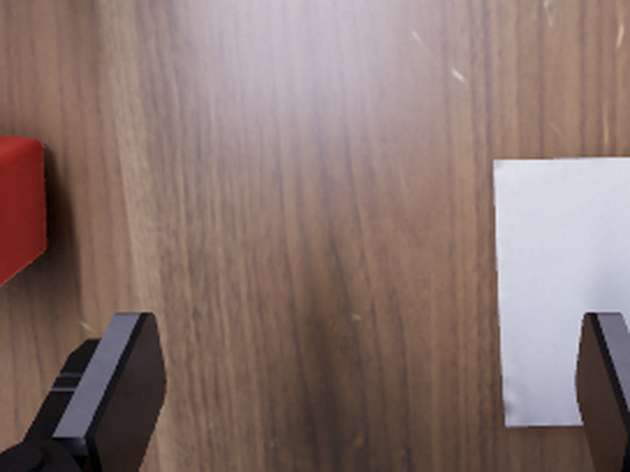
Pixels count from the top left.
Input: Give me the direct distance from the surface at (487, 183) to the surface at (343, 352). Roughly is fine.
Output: Around 8 centimetres, point to point.
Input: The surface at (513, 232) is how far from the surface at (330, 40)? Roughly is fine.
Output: I'd say 9 centimetres.
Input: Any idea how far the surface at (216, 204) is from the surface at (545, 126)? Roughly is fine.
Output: I'd say 12 centimetres.
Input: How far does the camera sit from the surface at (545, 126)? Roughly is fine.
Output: 28 centimetres or so.
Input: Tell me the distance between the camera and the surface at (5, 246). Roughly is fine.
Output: It's about 28 centimetres away.
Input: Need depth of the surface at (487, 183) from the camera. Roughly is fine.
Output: Depth: 29 centimetres.
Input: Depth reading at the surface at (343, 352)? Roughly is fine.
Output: The surface at (343, 352) sits about 31 centimetres away.
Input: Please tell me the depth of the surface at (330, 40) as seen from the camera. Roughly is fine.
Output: About 28 centimetres.
